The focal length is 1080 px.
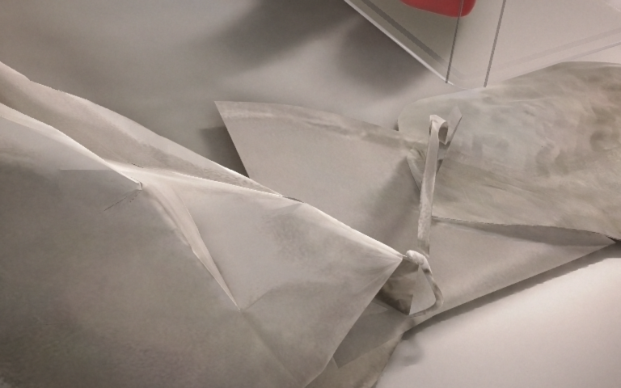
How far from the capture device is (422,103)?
1.651ft

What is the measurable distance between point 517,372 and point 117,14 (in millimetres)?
275

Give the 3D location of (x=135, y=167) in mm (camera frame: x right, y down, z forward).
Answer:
(-63, -9, 386)

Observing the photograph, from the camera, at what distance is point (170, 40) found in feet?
1.724

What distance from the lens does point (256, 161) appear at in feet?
1.480

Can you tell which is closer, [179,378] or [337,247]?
[179,378]

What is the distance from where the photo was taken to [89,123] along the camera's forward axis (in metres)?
0.403

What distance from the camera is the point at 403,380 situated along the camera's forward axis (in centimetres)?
37.6

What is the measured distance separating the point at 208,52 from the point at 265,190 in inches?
5.72

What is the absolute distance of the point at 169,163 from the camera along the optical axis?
1.325 feet

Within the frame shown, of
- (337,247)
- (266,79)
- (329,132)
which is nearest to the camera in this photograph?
(337,247)

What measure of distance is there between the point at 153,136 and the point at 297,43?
5.67 inches

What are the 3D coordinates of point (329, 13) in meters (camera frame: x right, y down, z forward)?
(0.010, -0.095, 0.564)

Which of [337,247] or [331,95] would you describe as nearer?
[337,247]

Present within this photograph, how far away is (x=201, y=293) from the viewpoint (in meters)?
0.339

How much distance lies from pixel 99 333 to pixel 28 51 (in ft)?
0.701

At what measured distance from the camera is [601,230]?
443 millimetres

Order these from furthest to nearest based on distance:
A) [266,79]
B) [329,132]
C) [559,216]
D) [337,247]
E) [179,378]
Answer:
[266,79] → [329,132] → [559,216] → [337,247] → [179,378]

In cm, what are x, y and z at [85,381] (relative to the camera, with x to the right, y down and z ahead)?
(-6.8, 5.7, 32.6)

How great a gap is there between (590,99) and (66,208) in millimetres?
282

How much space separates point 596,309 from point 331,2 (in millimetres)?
238

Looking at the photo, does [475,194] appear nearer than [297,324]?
No

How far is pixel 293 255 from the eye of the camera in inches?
13.93
